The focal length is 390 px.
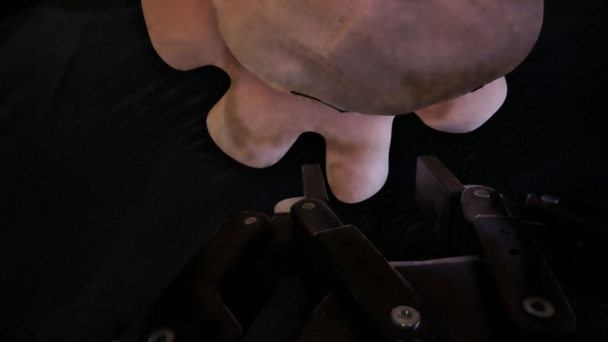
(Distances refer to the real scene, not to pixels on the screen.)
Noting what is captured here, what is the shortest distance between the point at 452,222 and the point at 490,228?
0.130ft

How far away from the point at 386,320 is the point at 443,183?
81 millimetres

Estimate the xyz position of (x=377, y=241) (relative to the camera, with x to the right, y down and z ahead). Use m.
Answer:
(0.040, 0.038, 0.214)

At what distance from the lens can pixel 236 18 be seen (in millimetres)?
119

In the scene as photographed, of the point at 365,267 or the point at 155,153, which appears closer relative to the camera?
the point at 365,267

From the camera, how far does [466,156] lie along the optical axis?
20.6 centimetres

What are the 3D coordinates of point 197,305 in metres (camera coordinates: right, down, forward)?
(-0.023, 0.029, 0.086)

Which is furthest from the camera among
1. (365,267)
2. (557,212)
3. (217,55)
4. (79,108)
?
(79,108)

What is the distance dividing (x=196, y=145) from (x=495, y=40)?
14.3 cm

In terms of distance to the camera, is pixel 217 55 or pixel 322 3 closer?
pixel 322 3

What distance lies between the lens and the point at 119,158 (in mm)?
199

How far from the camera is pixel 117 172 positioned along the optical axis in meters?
0.201

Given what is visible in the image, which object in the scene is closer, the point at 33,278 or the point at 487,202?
the point at 487,202

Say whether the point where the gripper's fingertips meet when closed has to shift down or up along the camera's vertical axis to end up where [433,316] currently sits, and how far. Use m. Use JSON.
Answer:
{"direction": "down", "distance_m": 0.024}

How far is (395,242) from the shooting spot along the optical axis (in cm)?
21.5

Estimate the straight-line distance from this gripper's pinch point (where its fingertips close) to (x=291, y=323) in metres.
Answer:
0.103

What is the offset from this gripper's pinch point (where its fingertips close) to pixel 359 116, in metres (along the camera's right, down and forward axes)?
(-0.003, -0.028, 0.002)

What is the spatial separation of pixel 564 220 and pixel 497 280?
0.047m

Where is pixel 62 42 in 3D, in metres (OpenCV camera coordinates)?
(-0.114, -0.061, 0.186)

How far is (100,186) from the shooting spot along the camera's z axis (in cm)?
20.2

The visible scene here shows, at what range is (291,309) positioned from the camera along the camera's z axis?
0.727 ft

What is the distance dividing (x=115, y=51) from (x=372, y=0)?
0.141 meters

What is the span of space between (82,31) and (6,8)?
10.8 centimetres

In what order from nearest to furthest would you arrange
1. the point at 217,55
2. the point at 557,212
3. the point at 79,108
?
the point at 557,212 → the point at 217,55 → the point at 79,108

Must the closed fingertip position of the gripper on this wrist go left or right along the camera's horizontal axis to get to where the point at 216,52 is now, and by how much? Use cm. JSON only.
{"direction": "left", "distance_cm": 6.3}

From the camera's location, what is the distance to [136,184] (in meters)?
0.203

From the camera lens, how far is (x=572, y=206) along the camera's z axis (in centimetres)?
11.5
